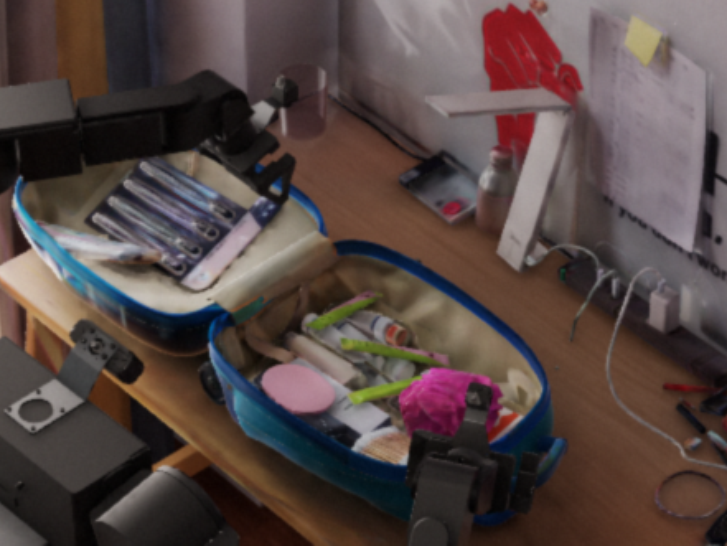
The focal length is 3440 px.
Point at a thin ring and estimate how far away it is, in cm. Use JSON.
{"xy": [691, 485], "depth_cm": 425.9}
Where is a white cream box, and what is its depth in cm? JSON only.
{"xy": [355, 424], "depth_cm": 427.2}
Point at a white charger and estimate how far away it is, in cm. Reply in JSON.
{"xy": [668, 297], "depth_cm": 441.7}
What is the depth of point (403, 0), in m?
4.694
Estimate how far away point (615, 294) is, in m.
4.502
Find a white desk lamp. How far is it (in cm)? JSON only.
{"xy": [528, 188], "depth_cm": 453.3}
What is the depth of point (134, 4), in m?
4.766
